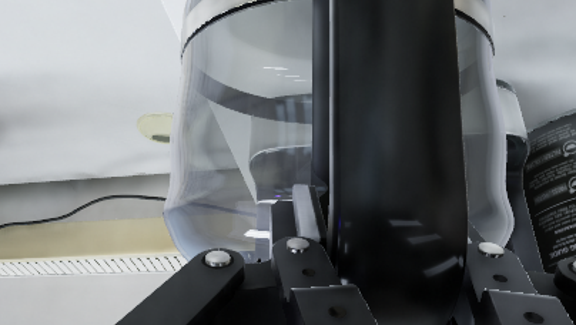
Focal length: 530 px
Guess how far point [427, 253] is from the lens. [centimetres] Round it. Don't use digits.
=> Twelve centimetres.
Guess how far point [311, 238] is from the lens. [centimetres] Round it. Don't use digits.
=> Thirteen centimetres.
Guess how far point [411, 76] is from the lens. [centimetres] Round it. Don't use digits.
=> Twelve centimetres.
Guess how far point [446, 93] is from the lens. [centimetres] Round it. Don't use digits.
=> Thirteen centimetres.
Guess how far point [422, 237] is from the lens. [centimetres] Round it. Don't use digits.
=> Twelve centimetres.
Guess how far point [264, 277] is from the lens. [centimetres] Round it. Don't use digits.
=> Twelve centimetres.
